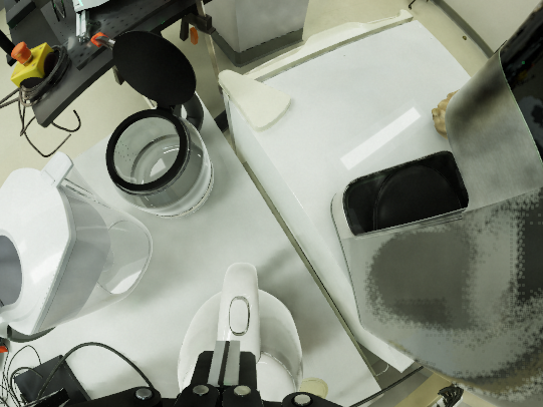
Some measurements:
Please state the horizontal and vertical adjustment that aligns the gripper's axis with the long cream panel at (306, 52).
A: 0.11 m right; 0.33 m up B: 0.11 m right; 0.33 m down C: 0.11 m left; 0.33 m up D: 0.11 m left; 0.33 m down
A
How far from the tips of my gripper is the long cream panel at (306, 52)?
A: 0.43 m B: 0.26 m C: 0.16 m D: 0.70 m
A
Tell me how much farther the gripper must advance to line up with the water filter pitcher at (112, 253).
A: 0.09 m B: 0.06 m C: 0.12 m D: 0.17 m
D
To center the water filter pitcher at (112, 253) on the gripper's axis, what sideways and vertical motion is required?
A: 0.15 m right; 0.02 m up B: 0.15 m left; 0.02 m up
B
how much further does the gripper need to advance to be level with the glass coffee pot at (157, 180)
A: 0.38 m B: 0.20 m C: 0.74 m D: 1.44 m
B
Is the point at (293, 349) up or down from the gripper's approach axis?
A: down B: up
A
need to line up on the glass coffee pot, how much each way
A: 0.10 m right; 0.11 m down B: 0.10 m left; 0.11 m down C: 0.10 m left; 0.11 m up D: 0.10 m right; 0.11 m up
C
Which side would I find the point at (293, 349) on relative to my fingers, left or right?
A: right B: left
A
